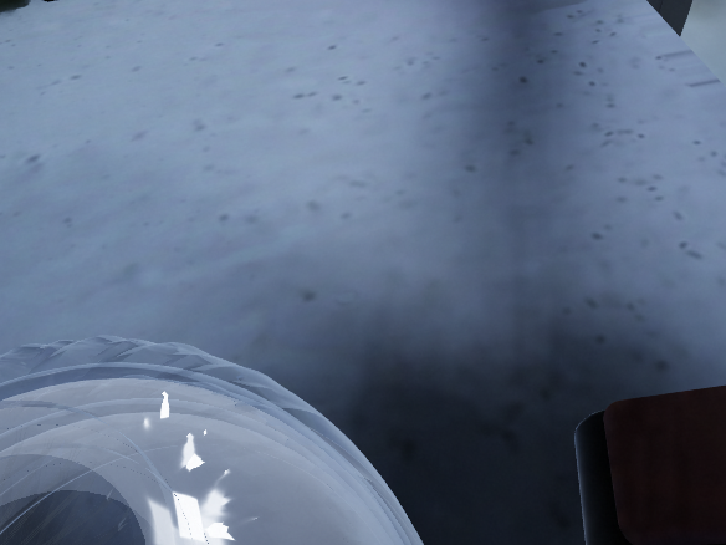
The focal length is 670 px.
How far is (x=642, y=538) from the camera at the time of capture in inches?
3.53

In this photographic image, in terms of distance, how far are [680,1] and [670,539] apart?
666 mm

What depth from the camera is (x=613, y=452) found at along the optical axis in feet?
0.324

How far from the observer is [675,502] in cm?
9.0

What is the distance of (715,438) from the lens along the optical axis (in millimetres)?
94

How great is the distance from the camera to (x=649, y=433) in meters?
0.098

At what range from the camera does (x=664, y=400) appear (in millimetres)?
101

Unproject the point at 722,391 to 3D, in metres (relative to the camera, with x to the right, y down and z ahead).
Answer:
(0.052, 0.017, 0.098)

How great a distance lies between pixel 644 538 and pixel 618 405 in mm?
20

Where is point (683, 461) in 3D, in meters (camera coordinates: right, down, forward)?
(0.044, 0.026, 0.093)

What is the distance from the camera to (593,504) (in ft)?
0.329

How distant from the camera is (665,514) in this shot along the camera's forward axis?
0.295 feet

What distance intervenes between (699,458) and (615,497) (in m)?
0.012

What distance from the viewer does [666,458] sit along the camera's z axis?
95mm

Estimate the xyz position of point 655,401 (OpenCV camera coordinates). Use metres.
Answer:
(0.044, 0.019, 0.101)
